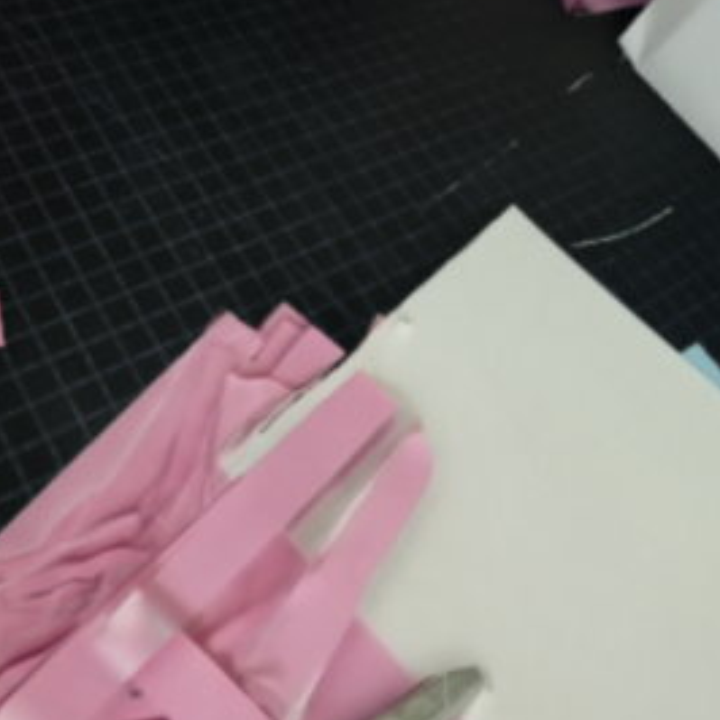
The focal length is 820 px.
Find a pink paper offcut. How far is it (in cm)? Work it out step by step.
Position in the image: (155, 596)
Opposite edges: (146, 562), (197, 612)
Apparent size = sqrt((197 - 146)**2 + (612 - 562)**2) = 71 px
Physical size ~ 1.7 cm
Depth = focal length * physical size / apparent size = 820 * 1.7 / 71 = 19.6 cm
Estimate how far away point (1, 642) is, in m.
0.19
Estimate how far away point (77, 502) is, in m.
0.21
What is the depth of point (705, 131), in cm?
34.6
